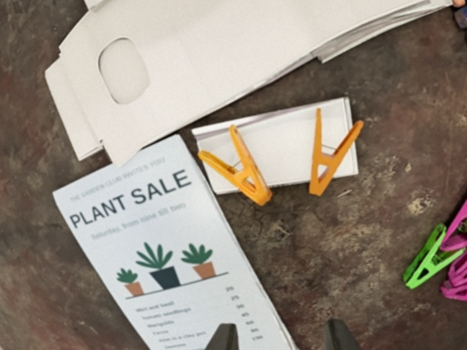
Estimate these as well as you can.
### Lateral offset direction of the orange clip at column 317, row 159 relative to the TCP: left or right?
right

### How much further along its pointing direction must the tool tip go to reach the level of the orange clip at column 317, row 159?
13.0 cm

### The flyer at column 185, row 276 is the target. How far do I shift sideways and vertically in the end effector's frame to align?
left by 7.5 cm; down by 11.2 cm

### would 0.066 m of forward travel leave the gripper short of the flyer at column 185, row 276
yes

